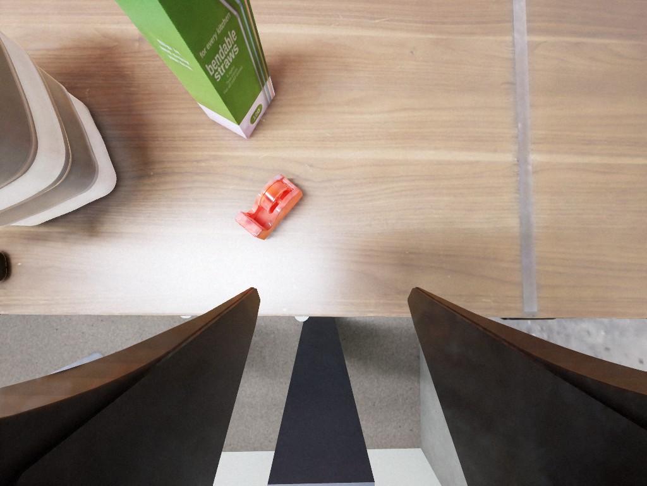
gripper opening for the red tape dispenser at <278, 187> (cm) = 4.7
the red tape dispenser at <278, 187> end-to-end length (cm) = 8.2
